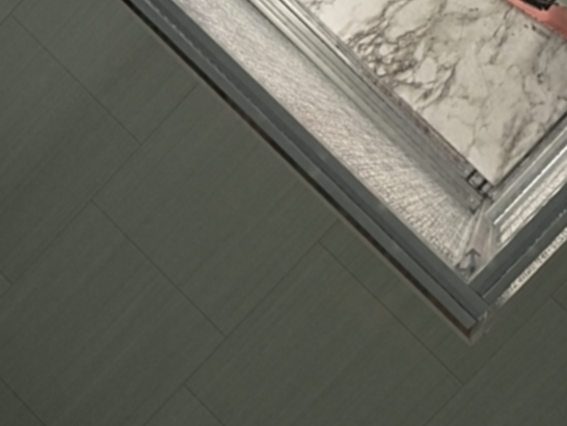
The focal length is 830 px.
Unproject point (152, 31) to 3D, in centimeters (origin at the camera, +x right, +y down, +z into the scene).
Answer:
(-13.0, -18.3, 85.0)

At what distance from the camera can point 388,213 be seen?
77.1cm

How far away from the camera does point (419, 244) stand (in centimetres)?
76.6

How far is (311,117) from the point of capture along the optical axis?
3.137 feet

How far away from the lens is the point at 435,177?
1708 millimetres

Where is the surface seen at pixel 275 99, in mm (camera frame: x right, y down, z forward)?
(-7, -108, 793)

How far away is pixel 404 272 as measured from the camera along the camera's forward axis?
816 mm

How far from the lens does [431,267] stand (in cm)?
77.3

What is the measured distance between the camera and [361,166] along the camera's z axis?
0.957 m

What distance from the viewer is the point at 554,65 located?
1.597 m

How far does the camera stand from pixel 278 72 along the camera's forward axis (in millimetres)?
1077
